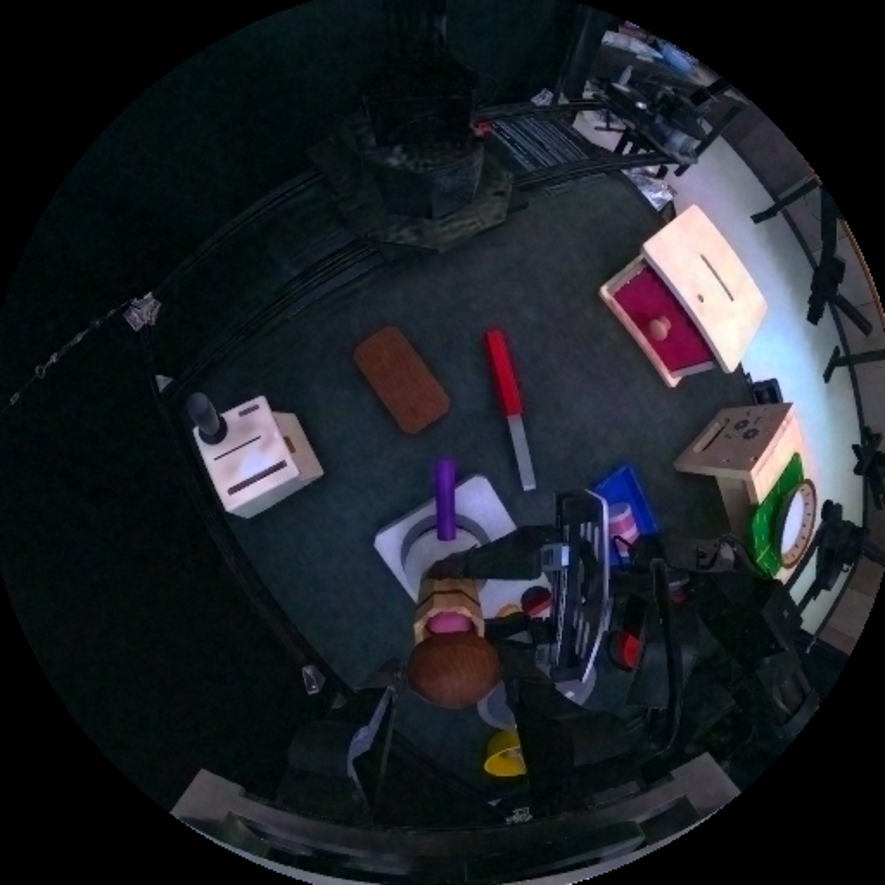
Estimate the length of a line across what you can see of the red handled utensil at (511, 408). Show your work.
Physical span ≈ 16.5 cm
Opposite edges: (492, 332), (532, 489)
Span in the image = sqrt((532 - 492)^2 + (489 - 332)^2) = 162 px
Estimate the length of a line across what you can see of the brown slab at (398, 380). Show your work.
Physical span ≈ 5.5 cm
Opposite edges: (378, 395), (423, 363)
Span in the image = sqrt((423 - 378)^2 + (395 - 363)^2) = 55 px
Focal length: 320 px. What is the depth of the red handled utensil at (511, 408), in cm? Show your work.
Depth = focal length * physical span / span in the image = 320 * 16.5 / 162 = 32.6 cm
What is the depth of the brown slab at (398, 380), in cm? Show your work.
Depth = focal length * physical span / span in the image = 320 * 5.5 / 55 = 32.0 cm
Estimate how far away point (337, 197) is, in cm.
28.0
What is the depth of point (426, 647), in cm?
12.1
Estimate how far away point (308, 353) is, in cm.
31.9
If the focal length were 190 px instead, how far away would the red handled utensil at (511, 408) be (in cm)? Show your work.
Depth = focal length * physical span / span in the image = 190 * 16.5 / 162 = 19.4 cm
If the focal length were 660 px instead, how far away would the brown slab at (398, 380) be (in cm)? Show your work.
Depth = focal length * physical span / span in the image = 660 * 5.5 / 55 = 66.0 cm
